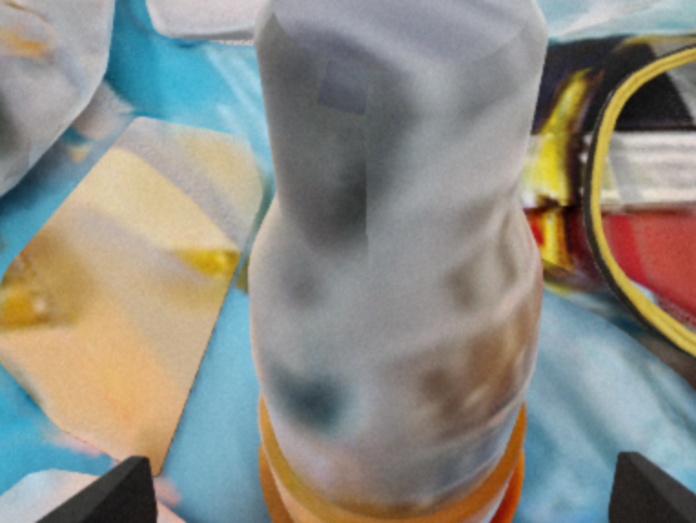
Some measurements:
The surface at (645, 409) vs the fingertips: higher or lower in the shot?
higher
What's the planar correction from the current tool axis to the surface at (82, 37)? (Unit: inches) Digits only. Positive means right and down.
[-3.7, -2.1]
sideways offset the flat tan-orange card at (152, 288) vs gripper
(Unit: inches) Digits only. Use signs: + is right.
-2.5
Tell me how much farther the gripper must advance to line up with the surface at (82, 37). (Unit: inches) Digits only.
4.8
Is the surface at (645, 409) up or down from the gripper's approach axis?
down
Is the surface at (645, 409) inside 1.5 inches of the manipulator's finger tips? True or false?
false
